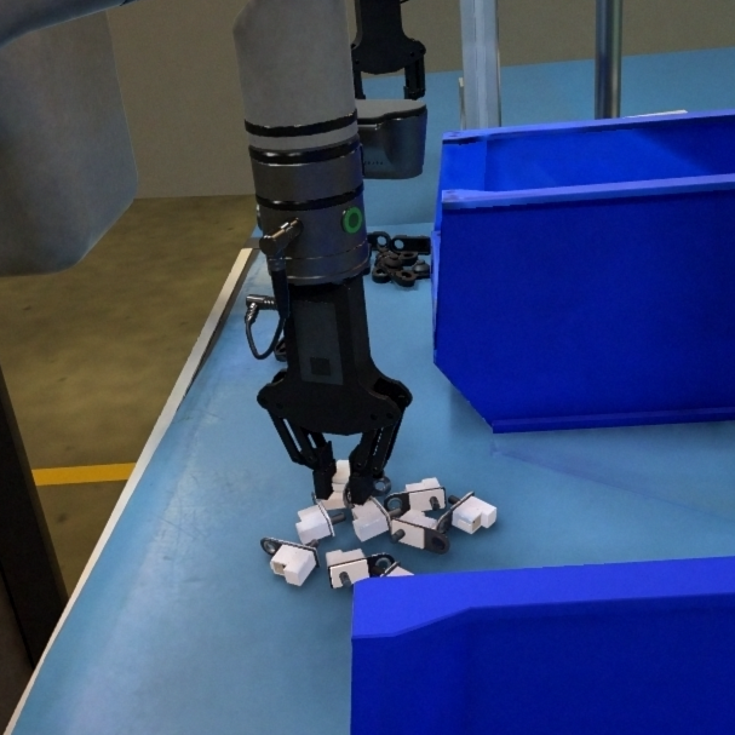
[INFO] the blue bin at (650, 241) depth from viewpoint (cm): 68.7
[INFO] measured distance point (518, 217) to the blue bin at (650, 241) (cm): 9.2
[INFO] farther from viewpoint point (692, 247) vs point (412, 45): point (412, 45)
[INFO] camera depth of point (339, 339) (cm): 56.1
